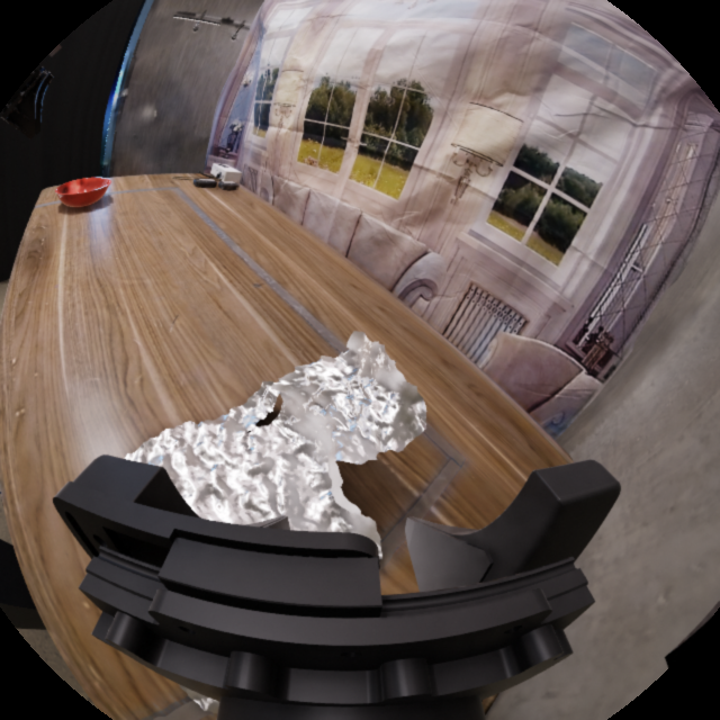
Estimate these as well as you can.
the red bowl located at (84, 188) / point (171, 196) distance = 0.282 metres.
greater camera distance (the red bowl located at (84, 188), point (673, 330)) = The red bowl located at (84, 188).
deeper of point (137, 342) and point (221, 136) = Point (221, 136).
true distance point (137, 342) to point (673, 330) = 0.954 metres.
